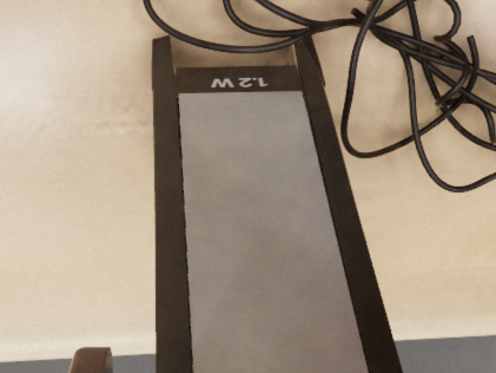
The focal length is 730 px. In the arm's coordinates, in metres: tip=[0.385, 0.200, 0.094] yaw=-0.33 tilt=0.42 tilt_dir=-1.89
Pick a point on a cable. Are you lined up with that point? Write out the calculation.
Cable: pixel (428, 67)
Where the gripper would land: (236, 30)
Offset right in the picture: about 0.080 m
Offset up in the picture: about -0.016 m
Picture right, in the arm's axes = (cos(yaw), sin(yaw)) = (cos(-0.33), sin(-0.33)) = (0.946, -0.324)
Picture up, in the arm's axes = (-sin(yaw), cos(yaw)) = (0.324, 0.946)
Move = offset right * picture right + offset up * picture up = 0.080 * (0.946, -0.324) + (-0.016) * (0.324, 0.946) = (0.070, -0.041) m
Target = tip + move = (0.385, 0.200) + (0.070, -0.041) = (0.455, 0.159) m
Distance to move = sqrt(0.070^2 + (-0.041)^2) = 0.081 m
Lined up (within 0.02 m)? 0.081 >= 0.02, so no
